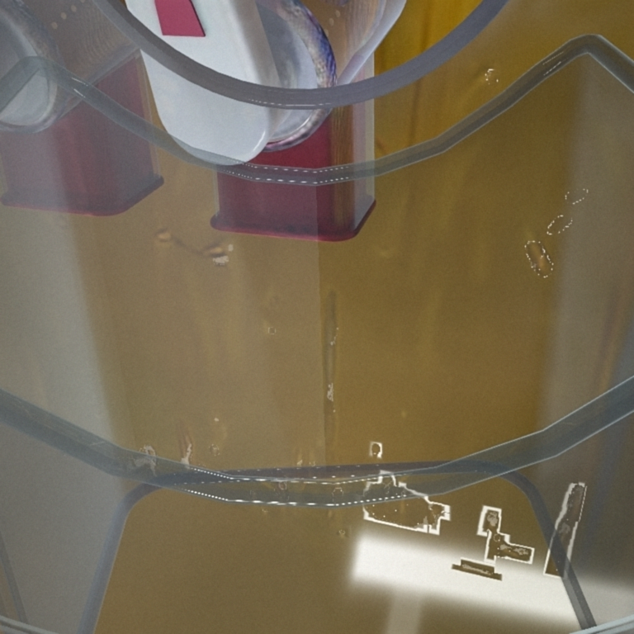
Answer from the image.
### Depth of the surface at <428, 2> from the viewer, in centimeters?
about 33.9 centimeters

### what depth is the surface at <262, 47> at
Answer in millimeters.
about 226 millimeters

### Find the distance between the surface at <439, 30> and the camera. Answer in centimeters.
about 34.3 centimeters

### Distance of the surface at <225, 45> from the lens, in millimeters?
about 217 millimeters

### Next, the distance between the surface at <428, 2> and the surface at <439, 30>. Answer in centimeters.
about 1.3 centimeters

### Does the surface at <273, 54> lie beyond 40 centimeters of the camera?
no

